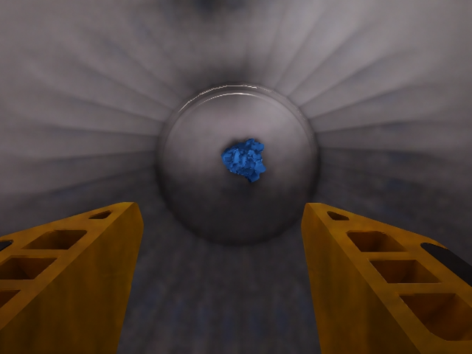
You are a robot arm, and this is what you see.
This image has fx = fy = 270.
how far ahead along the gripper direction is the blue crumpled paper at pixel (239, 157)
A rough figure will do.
17 centimetres
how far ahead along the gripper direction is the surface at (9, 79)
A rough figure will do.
4 centimetres
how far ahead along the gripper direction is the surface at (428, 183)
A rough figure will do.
4 centimetres
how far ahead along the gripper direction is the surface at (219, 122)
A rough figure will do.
21 centimetres
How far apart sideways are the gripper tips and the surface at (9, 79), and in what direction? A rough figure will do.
Left: 9 centimetres
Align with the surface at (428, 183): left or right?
Right
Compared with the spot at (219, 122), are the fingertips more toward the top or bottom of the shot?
Bottom
